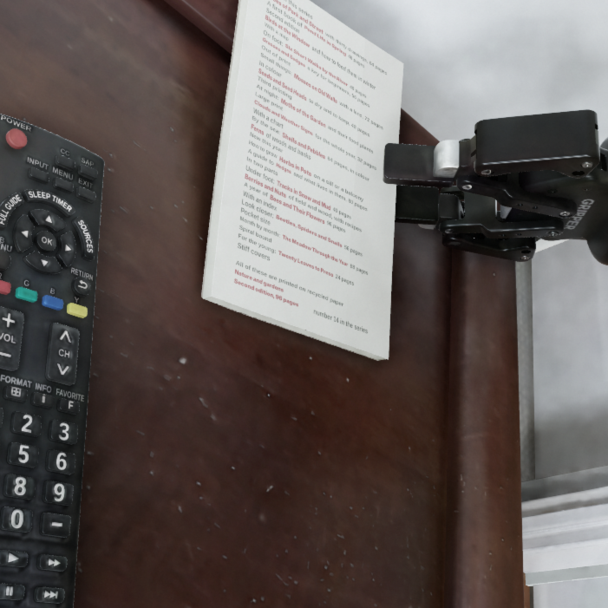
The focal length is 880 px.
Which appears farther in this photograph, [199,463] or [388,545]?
[388,545]

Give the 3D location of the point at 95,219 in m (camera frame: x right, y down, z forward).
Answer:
(-0.083, -0.034, 0.348)

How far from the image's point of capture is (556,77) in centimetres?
66.8

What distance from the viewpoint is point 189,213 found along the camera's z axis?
1.381 ft

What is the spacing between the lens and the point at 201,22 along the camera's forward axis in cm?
46.7

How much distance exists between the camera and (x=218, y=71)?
0.471 meters

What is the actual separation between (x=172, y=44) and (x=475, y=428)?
0.270 m

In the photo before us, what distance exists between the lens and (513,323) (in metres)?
0.556

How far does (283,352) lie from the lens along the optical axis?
0.439 m

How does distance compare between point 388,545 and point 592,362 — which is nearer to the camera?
point 388,545

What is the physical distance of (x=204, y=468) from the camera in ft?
1.245

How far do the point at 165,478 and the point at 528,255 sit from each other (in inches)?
11.33

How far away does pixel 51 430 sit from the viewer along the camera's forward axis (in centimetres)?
30.2

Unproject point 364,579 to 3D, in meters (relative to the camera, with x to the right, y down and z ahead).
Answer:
(0.029, 0.131, 0.430)

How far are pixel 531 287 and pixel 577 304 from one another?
171 mm

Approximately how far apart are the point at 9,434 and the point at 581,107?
0.544 m

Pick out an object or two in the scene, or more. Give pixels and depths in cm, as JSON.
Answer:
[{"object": "black remote", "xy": [39, 277], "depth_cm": 32.0}, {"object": "white book", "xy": [320, 179], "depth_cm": 47.2}]

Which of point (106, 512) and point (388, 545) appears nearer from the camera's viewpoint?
point (106, 512)
